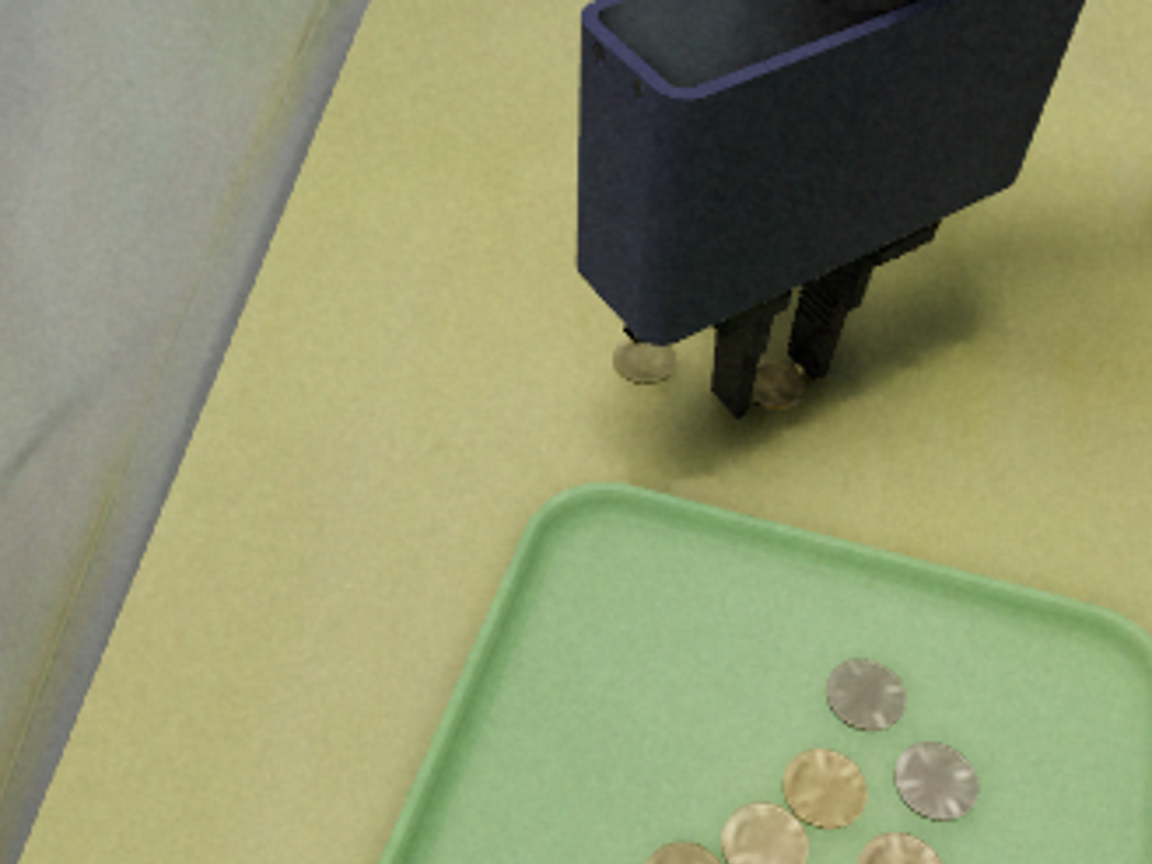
Width-wise, the silver token at (x=940, y=771) comes in at 24 mm.
Edge to edge, the silver coin at (x=863, y=704) spans 24 mm.
